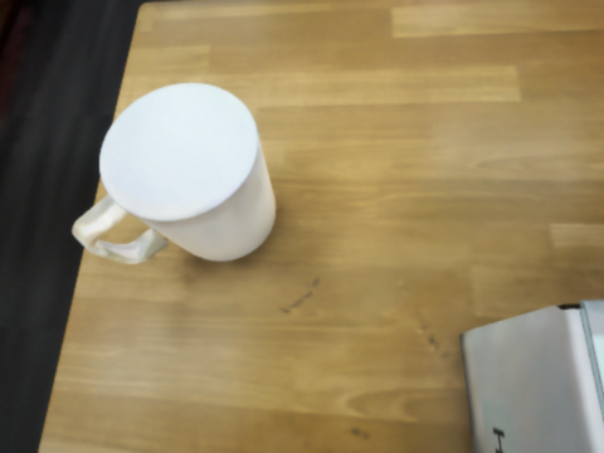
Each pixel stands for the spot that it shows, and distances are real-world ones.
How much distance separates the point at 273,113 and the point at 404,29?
11.0cm

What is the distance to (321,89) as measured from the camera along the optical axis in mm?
289

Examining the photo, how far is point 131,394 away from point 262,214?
0.125m

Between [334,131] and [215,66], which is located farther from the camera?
[215,66]

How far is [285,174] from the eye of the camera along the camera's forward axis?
0.270 m

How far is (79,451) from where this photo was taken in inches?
8.84

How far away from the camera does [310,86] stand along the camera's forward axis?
0.955 feet

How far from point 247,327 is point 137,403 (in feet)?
0.238

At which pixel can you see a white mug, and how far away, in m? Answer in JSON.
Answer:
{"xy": [186, 139], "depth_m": 0.188}

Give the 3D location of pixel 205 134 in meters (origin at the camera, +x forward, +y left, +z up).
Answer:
(0.188, 0.043, 0.041)

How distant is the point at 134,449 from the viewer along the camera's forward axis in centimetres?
22.3

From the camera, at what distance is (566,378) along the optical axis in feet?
0.399

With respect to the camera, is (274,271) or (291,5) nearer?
(274,271)

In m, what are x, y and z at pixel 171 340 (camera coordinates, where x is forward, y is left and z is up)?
(0.241, 0.075, -0.065)

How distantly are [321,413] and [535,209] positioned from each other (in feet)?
0.541

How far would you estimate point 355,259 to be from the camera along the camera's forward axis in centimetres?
24.7

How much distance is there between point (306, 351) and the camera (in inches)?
9.15

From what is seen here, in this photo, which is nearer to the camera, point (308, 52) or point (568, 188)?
point (568, 188)
